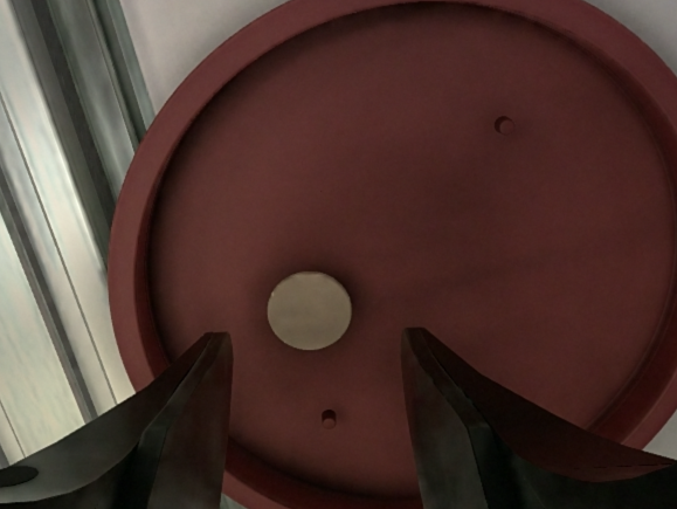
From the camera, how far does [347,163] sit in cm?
15.6

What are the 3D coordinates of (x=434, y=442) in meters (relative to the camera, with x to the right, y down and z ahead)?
(0.017, 0.034, 0.119)

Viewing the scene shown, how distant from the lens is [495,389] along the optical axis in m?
0.104

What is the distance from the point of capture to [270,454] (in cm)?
18.3

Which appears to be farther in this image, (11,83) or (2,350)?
(2,350)

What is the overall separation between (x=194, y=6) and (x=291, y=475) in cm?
12.6

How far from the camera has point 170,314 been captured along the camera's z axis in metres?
0.168

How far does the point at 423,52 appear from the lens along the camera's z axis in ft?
0.487

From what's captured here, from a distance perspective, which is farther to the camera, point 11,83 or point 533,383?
point 533,383

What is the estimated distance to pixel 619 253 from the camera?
0.547ft

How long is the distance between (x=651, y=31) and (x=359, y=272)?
87mm

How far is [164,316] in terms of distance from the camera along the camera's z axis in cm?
16.8

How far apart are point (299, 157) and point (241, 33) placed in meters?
0.033

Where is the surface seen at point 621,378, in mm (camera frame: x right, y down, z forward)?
(77, 34, 179)

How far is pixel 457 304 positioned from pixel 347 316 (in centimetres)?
2.9

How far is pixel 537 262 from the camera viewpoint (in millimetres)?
167

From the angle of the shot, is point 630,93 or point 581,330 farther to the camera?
point 581,330

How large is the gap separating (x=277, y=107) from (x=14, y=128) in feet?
0.199

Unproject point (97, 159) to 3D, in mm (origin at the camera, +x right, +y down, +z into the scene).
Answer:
(-64, -25, 173)

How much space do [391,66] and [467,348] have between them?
0.075 m

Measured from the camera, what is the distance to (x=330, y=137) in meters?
0.154
